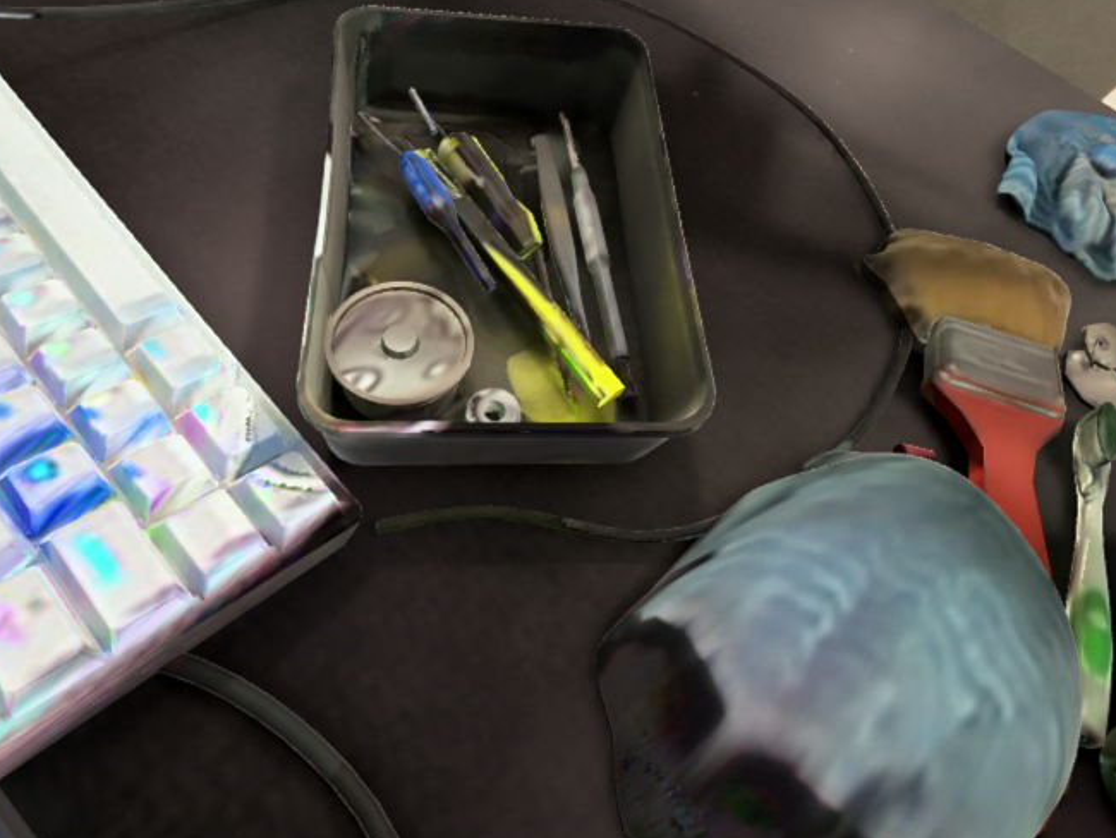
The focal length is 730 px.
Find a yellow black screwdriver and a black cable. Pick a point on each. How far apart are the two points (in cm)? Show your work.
Yellow black screwdriver: pixel (521, 224), depth ≈ 24.4 cm
Black cable: pixel (364, 814), depth ≈ 17.1 cm
Difference across the image ≈ 15.5 cm
Depth difference = 24.4 - 17.1 = 7.3 cm
Total distance = √(difference across the image² + depth difference²) = √(15.5² + 7.3²) = 17.1 cm
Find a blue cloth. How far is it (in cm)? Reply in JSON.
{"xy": [1073, 177], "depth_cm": 31.9}
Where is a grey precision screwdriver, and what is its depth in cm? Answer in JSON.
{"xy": [586, 227], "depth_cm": 26.0}
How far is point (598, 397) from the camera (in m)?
0.216
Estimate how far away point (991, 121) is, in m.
0.341
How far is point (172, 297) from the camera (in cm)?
21.3
